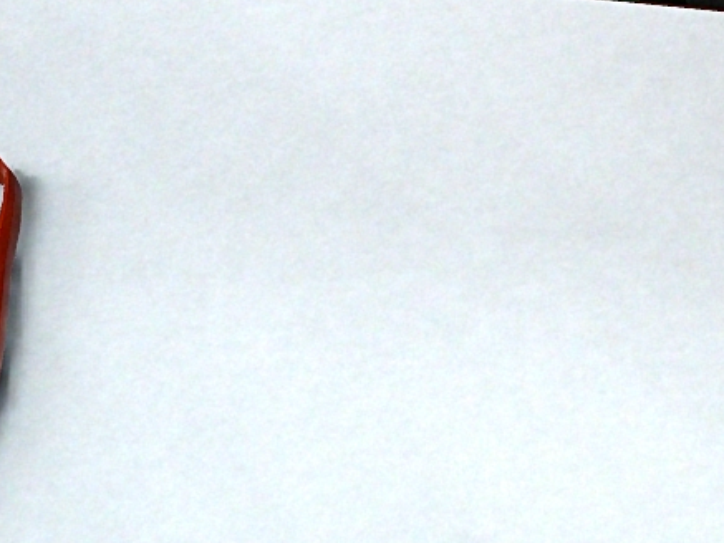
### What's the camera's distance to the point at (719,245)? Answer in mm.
The distance from the camera to the point at (719,245) is 463 millimeters.

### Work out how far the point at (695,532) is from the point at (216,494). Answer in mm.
The actual distance between the point at (695,532) and the point at (216,494) is close to 82 millimeters.

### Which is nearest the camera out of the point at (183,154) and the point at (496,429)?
Of the two, the point at (183,154) and the point at (496,429), the one nearest the camera is the point at (496,429).

